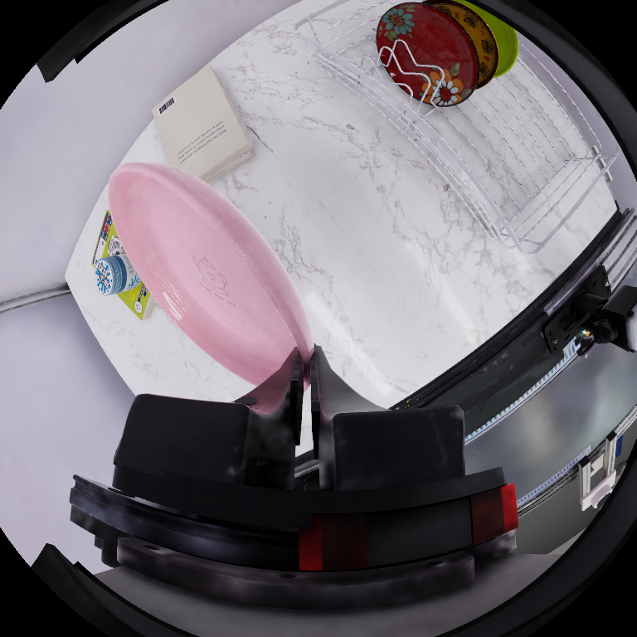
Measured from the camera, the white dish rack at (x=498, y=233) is 24.5 cm away.
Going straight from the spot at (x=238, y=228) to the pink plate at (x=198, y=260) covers 9.6 cm.
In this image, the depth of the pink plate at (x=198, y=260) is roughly 16.9 cm.
